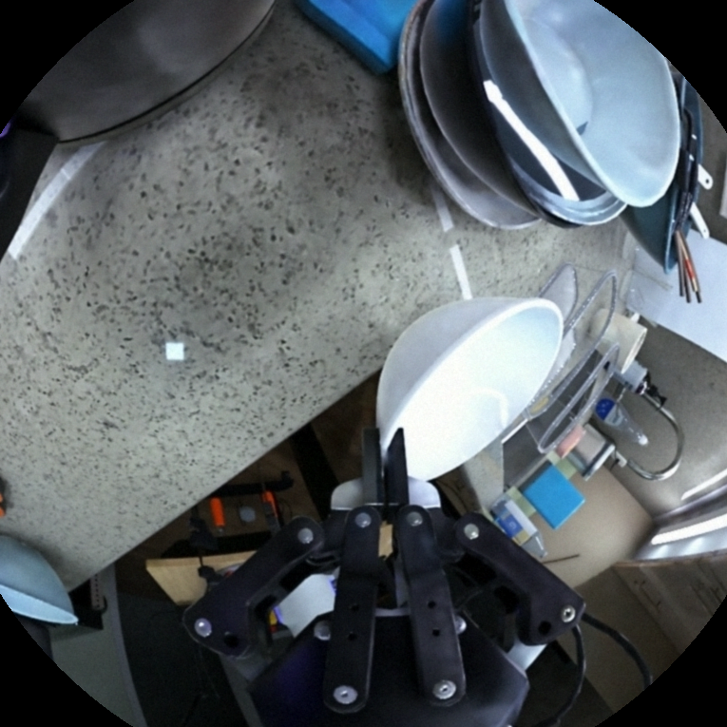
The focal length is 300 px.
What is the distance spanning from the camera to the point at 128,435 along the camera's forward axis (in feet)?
0.53

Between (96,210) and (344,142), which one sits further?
(344,142)

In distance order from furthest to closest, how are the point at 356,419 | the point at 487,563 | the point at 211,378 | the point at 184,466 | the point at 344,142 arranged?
the point at 356,419
the point at 184,466
the point at 211,378
the point at 344,142
the point at 487,563

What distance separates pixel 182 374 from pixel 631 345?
22.30 inches

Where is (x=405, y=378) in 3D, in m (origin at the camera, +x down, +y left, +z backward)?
(0.006, -0.016, -0.112)

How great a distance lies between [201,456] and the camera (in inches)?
7.96

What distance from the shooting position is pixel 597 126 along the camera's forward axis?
10.0 centimetres

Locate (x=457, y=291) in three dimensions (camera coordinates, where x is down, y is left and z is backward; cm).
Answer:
(-5.8, -7.5, -22.4)

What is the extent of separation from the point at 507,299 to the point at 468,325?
26 millimetres

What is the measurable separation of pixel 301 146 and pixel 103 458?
25.1cm

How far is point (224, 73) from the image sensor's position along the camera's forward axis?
7.9 cm

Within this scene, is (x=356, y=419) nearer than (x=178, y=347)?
No

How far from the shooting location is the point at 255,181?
12.1 centimetres

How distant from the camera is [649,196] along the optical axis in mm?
82

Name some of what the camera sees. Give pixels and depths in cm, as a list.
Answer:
- white bowl (466, 405): 19.7 cm
- light blue tilted bowl (627, 170): 9.3 cm
- clear plastic container (564, 408): 31.3 cm

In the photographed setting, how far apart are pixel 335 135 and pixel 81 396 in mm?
218

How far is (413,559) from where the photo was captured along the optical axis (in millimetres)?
76

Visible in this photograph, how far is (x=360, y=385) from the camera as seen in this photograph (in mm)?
1508
